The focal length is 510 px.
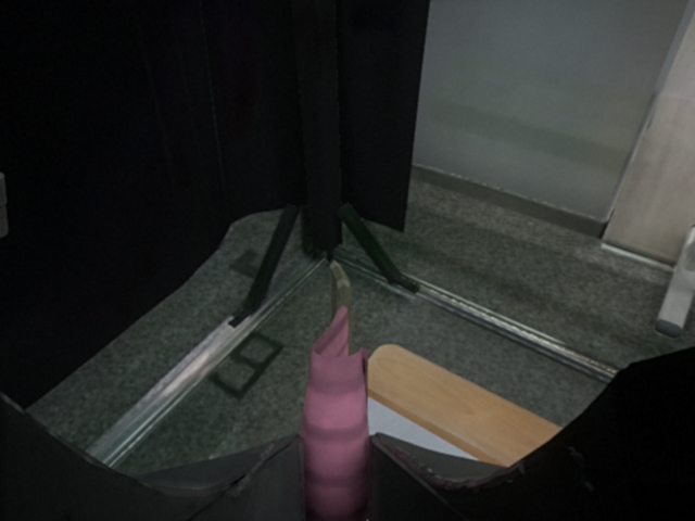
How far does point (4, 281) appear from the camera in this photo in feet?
3.230

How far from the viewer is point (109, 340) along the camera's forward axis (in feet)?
4.254

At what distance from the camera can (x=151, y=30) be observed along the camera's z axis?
1036mm

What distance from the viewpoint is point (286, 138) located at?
1540 mm

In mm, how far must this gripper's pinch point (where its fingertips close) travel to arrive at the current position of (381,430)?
509

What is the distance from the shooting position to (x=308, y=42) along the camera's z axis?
1189 millimetres

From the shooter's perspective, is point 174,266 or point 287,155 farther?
point 287,155

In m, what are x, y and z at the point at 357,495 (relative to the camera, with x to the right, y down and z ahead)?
(0.002, 0.042, 0.092)

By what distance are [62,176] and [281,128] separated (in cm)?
65.8

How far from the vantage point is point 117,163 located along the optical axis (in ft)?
3.622

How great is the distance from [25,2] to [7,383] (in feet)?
2.500

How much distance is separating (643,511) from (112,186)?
1.222m

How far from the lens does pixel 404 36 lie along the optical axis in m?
1.200

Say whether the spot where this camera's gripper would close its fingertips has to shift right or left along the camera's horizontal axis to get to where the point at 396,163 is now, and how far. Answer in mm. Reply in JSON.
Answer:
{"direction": "right", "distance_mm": 144}

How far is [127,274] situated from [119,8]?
0.607 m

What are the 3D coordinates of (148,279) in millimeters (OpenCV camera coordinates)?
(-515, 49, 1323)

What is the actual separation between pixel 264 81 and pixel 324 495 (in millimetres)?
1426

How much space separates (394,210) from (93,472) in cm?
159.5

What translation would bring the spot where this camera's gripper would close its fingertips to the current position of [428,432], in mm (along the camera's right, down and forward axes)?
(94, 162, 478)

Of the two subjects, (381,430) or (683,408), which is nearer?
(683,408)

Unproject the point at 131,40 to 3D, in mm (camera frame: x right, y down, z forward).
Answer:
(-409, -418, 973)

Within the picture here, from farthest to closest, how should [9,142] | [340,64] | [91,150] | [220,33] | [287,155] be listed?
[287,155] → [340,64] → [220,33] → [91,150] → [9,142]

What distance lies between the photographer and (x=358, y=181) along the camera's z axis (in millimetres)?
1602

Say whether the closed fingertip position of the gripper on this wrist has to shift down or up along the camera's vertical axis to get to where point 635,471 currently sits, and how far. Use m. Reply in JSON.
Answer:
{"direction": "up", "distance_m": 0.021}

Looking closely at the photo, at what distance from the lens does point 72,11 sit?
0.890 m

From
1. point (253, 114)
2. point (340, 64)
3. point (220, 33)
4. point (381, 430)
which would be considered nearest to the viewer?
point (381, 430)

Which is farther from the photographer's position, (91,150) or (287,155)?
(287,155)
